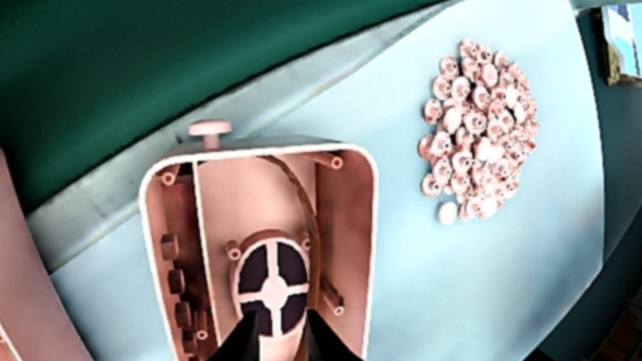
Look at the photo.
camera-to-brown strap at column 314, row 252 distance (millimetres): 165
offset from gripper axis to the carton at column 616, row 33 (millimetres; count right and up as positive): 358, 162
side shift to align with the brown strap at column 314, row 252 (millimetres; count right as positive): 17
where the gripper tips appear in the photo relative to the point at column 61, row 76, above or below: below
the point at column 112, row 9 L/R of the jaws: left
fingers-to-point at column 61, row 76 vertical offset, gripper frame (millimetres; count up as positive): 85
